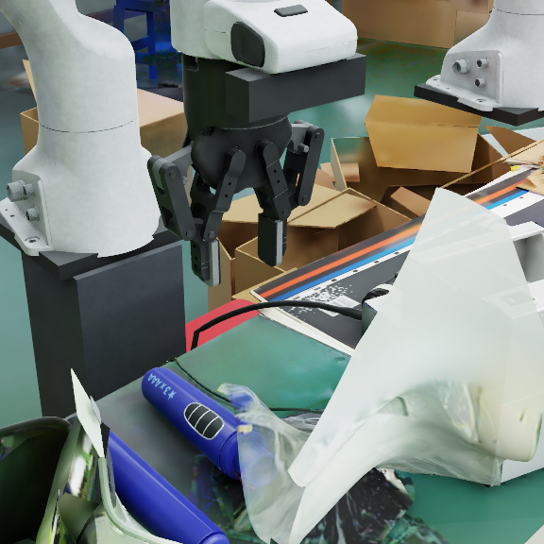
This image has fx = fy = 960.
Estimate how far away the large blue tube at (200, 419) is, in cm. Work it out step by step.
Actual span ≈ 3.6 cm
Edges: (185, 436), (217, 402)
Apparent span = √((217 − 185)² + (436 − 402)²) = 47 px
Depth = focal length × actual span ÷ apparent span = 960 × 3.6 ÷ 47 = 73.5 cm
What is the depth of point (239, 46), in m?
0.58
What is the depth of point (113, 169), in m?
1.03
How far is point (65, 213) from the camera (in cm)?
104.9
